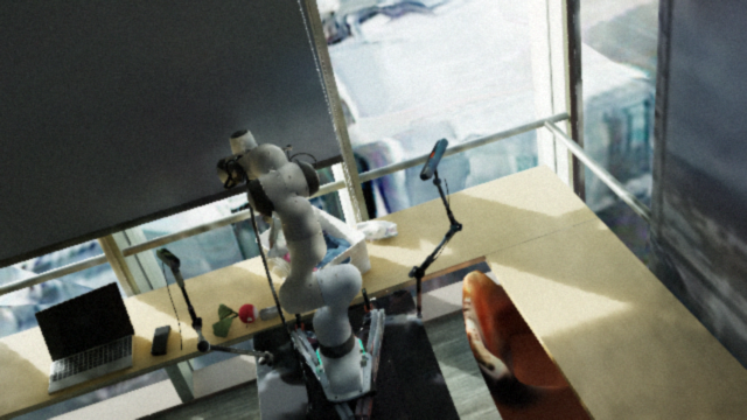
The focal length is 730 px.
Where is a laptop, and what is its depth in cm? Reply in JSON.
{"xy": [74, 330], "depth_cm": 278.5}
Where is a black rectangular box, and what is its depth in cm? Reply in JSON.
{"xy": [162, 343], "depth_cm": 272.6}
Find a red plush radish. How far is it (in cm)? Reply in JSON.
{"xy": [250, 315], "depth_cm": 271.2}
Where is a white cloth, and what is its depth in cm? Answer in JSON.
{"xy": [389, 230], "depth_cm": 301.5}
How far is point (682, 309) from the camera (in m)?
2.403
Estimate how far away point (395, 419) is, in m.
2.238
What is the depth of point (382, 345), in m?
2.495
